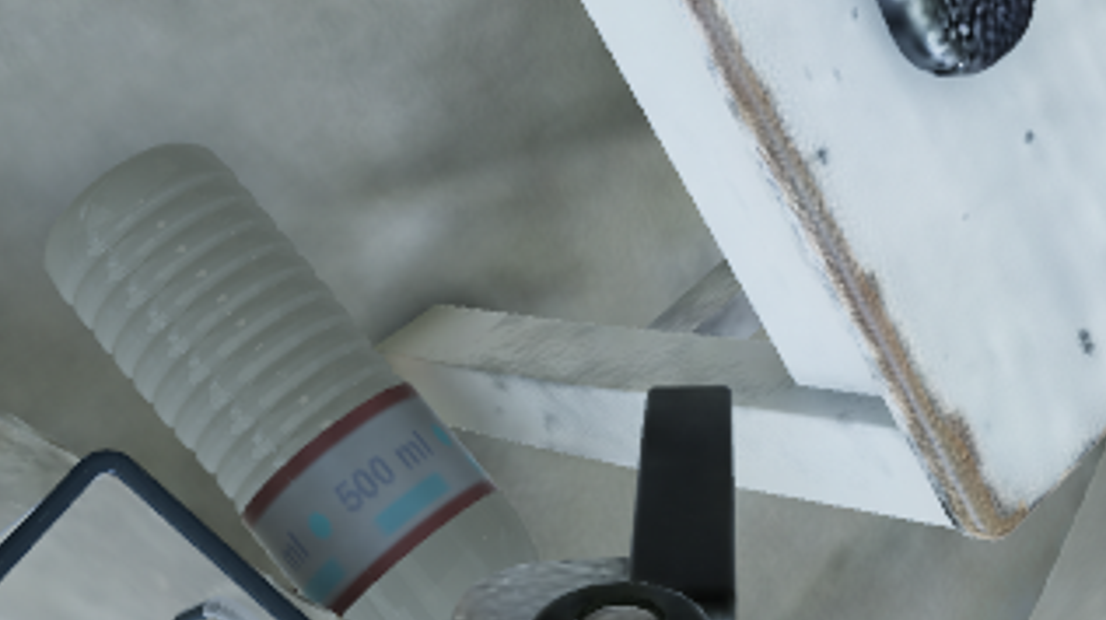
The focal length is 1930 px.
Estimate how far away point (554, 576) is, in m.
0.132
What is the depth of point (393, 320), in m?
0.635
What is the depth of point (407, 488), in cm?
53.8
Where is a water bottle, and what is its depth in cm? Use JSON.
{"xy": [369, 516], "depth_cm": 53.4}
